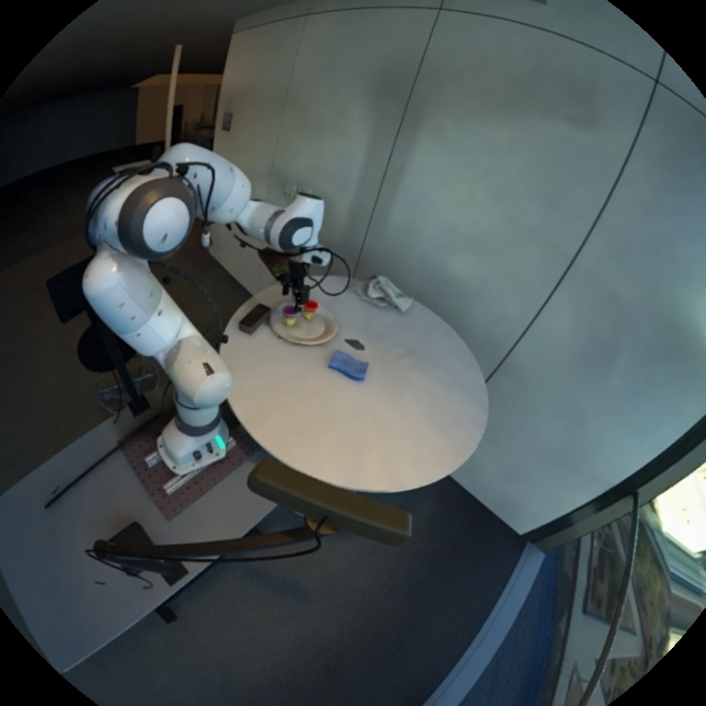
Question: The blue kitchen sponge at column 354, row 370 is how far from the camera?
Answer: 34.6 in.

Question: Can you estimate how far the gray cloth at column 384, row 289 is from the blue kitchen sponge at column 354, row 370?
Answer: 17.2 in.

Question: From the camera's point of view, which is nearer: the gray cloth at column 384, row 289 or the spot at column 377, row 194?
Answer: The gray cloth at column 384, row 289.

